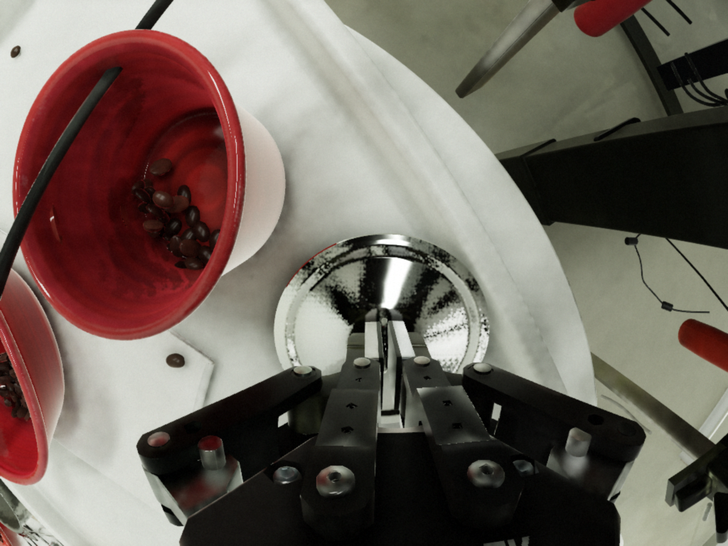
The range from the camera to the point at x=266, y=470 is 6.7 cm.
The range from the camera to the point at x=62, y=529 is 20.3 cm.
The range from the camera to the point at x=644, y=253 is 90.4 cm.
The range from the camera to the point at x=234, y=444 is 8.0 cm.
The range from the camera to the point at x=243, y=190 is 8.2 cm.
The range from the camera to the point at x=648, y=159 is 16.4 cm.
